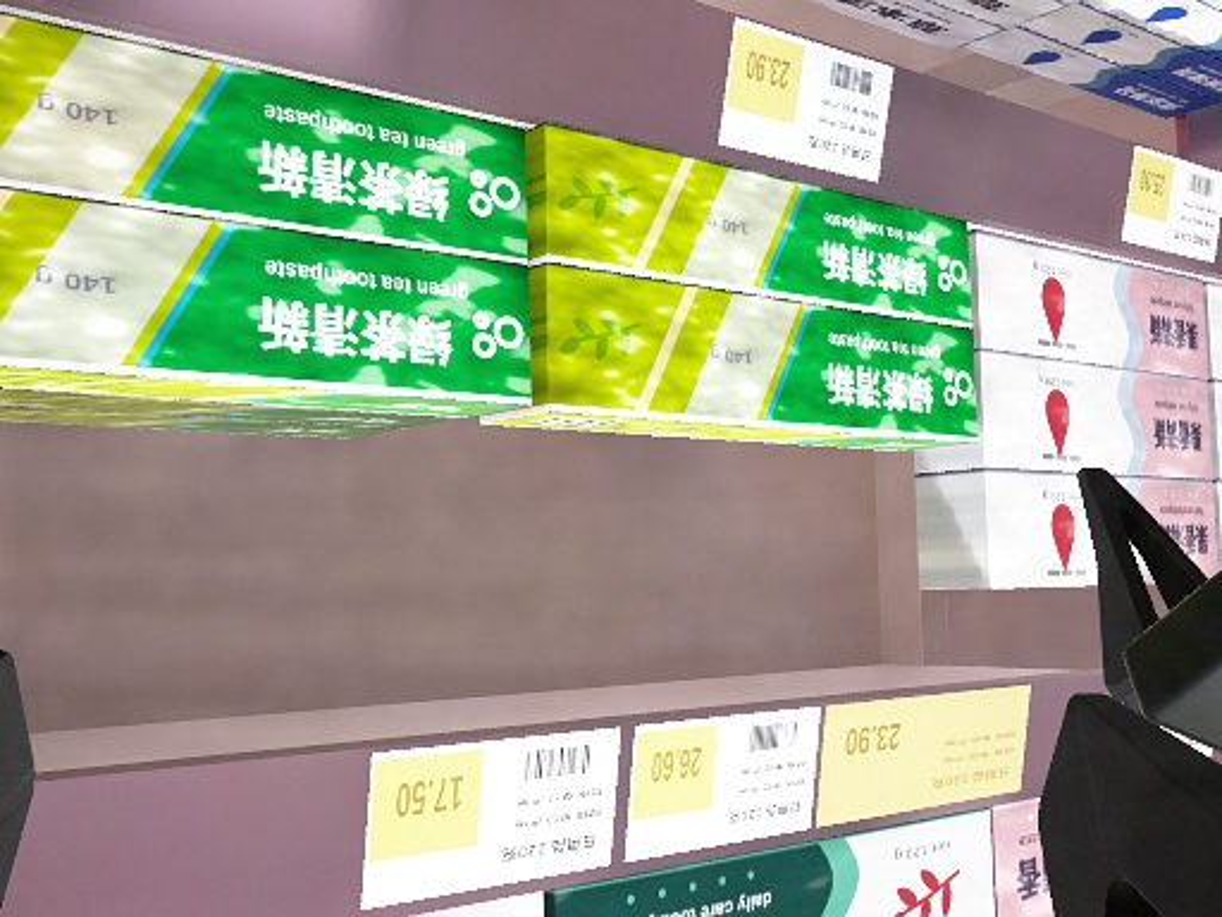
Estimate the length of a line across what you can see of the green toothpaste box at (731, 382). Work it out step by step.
Real span ≈ 5.6 cm
Endpoints: (728, 439), (738, 291)
Apparent span = √((738 - 728)² + (439 - 291)²) = 148 px
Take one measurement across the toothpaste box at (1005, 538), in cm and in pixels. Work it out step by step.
Real span ≈ 5.0 cm
Endpoints: (1003, 468), (1007, 587)
Apparent span = √((1007 - 1003)² + (587 - 468)²) = 119 px
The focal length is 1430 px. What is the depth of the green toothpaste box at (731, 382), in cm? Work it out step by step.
Distance = focal length × real span / apparent span = 1430 × 5.6 / 148 = 54.1 cm
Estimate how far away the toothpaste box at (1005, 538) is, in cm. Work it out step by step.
Distance = focal length × real span / apparent span = 1430 × 5.0 / 119 = 60.1 cm
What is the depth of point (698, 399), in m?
0.490
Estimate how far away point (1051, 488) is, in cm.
63.3
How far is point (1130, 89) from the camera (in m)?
0.878
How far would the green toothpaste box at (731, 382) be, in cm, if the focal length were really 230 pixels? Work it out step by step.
Distance = focal length × real span / apparent span = 230 × 5.6 / 148 = 8.7 cm
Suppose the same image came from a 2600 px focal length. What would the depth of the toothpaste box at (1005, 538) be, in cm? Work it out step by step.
Distance = focal length × real span / apparent span = 2600 × 5.0 / 119 = 109.2 cm
